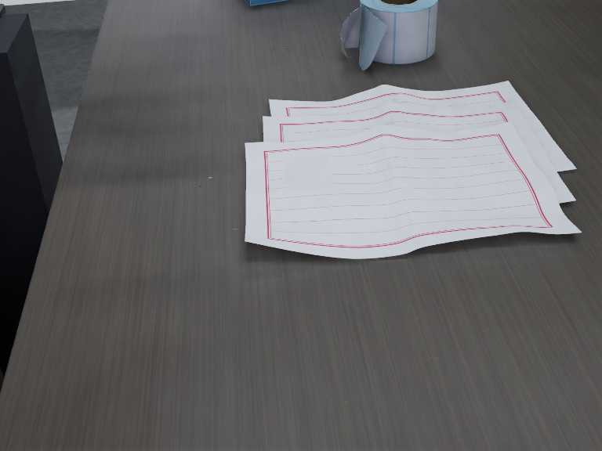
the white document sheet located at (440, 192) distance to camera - 0.666m
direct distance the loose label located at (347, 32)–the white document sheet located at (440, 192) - 0.316m
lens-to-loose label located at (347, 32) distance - 0.910m
